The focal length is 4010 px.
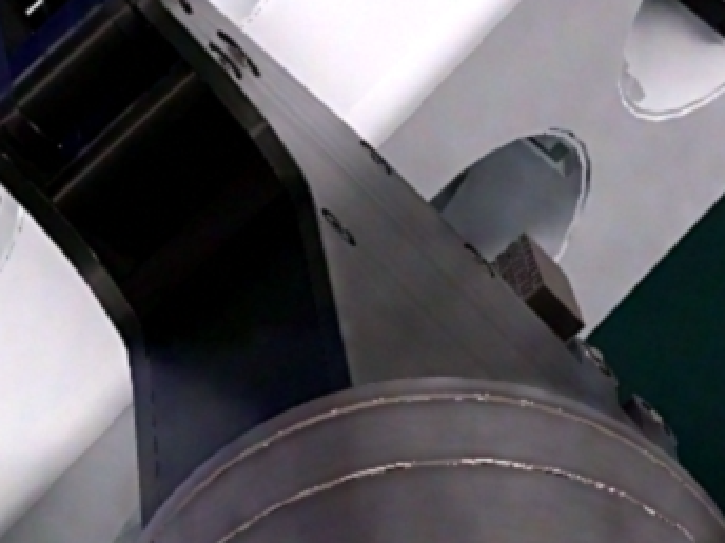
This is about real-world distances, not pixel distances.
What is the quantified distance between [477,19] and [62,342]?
6.2 cm

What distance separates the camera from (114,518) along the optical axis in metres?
0.487

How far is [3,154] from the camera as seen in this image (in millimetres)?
394

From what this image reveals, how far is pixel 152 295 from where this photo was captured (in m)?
0.389

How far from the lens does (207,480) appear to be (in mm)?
322

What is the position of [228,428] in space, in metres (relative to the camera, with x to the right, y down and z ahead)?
(-0.012, 0.014, 0.351)

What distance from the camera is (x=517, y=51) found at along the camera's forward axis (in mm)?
484

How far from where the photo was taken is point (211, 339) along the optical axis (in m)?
0.372

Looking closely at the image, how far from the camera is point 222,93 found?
1.282 ft

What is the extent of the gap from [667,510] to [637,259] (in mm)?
230

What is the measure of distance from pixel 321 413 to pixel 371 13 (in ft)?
0.532

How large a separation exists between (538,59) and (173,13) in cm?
10.6

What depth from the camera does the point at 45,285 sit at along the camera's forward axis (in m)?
0.477

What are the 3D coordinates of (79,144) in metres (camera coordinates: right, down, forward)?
(-0.029, -0.013, 0.407)

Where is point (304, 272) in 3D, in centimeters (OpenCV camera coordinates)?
(-0.5, 0.0, 36.7)

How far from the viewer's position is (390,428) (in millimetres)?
315
